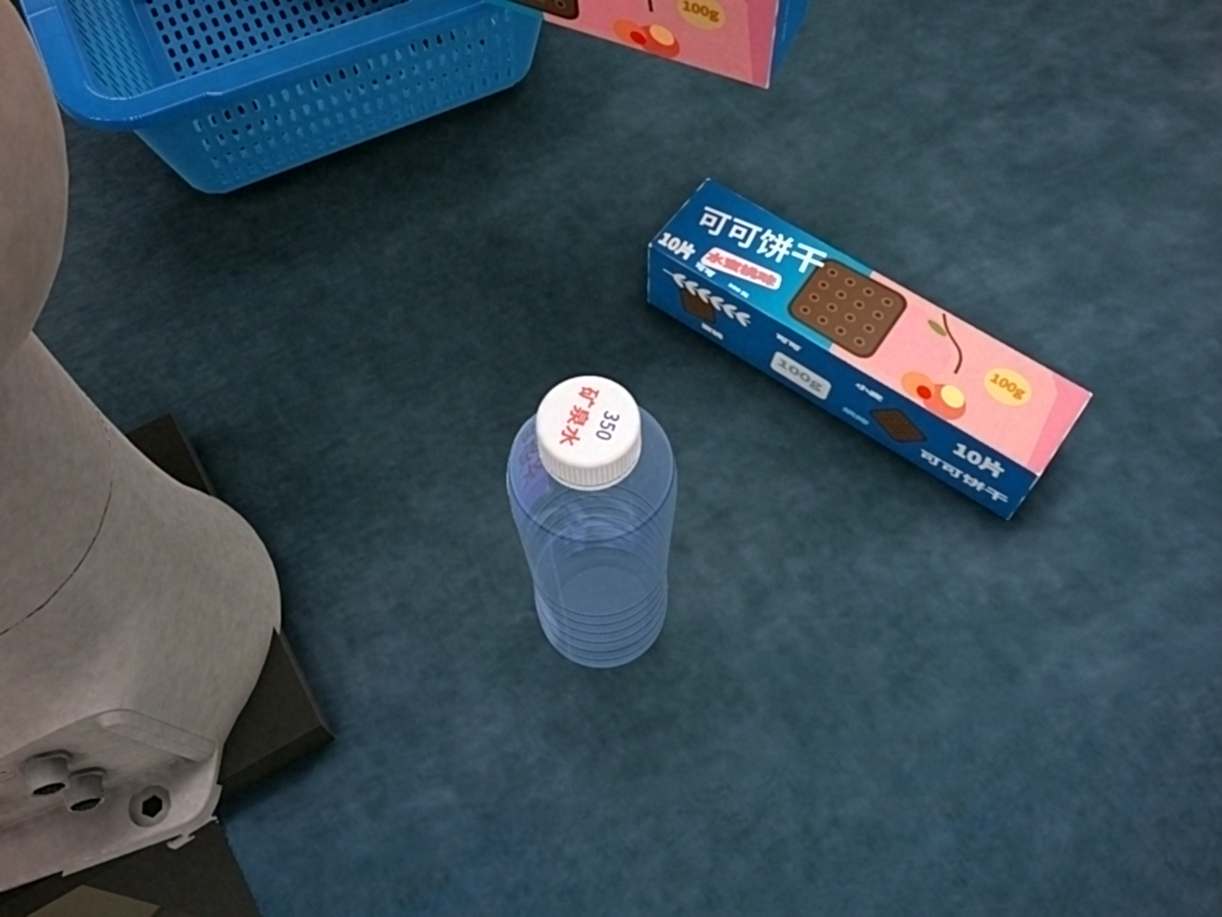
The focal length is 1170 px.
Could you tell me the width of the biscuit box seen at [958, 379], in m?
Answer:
Close to 0.067 m.
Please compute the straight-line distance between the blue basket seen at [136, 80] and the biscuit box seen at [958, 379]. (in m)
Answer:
Estimated: 0.452 m.
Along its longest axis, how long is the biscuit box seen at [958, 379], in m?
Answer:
0.205 m.
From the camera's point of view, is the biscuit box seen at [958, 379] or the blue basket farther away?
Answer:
The blue basket.
